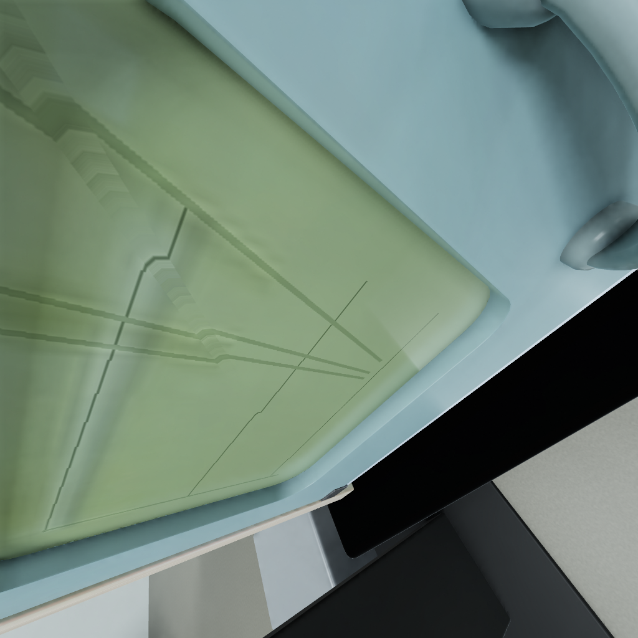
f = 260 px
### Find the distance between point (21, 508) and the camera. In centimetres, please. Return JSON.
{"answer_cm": 7.2}

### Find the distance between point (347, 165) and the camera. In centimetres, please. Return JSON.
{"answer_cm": 4.1}

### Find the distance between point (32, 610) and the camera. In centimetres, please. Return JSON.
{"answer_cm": 10.7}

